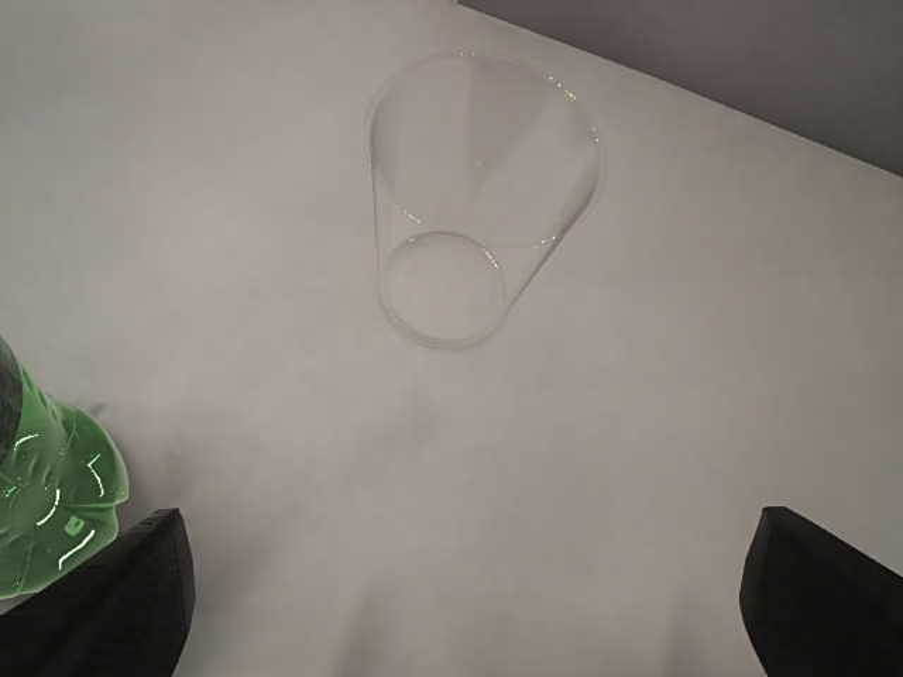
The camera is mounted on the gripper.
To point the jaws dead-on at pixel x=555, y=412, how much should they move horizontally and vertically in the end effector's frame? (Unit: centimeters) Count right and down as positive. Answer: 4.0, 4.0
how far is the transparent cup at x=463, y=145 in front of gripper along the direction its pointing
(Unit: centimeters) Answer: 16.1
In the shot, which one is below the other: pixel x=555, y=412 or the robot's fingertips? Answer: the robot's fingertips
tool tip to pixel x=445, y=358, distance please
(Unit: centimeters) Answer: 15.9
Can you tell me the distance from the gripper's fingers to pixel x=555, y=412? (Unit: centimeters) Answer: 15.9
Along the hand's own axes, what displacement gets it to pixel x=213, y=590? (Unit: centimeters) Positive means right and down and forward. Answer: -8.3, 7.8, 8.9
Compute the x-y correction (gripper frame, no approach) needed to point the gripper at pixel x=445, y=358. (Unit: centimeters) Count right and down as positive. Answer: -0.4, 2.1
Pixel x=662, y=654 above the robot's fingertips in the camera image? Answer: no
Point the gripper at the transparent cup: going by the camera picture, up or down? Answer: up
